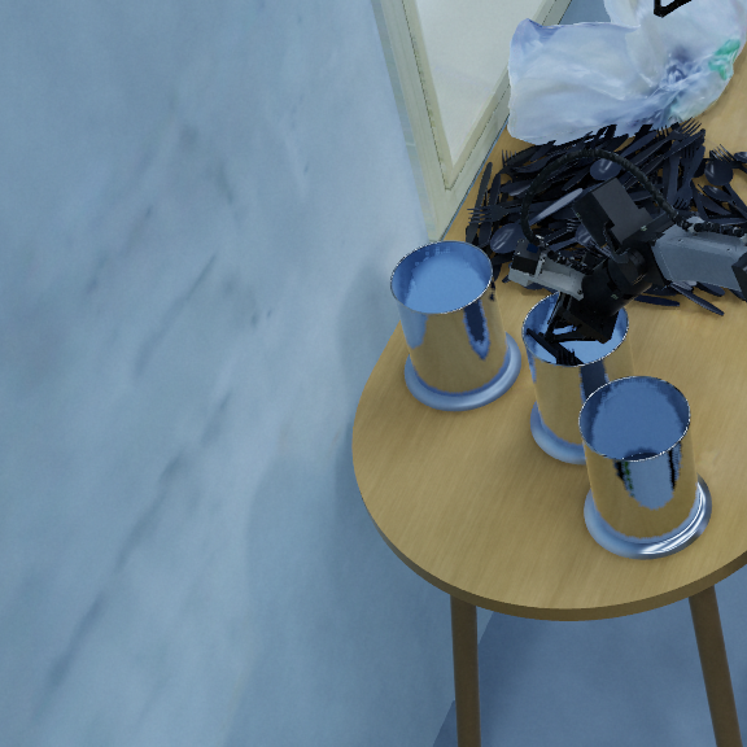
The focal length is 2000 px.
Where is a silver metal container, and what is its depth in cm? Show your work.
Location: (446, 358)
Edge pixels: (423, 245), (476, 408)
Size in pixels = sqrt((476 - 423)**2 + (408 - 245)**2) = 171 px
Real size ~ 21.8 cm
Distance = focal length * real size / size in pixels = 2000 * 21.8 / 171 = 255.0 cm
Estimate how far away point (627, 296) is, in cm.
230.9
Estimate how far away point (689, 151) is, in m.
2.79
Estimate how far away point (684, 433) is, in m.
2.25
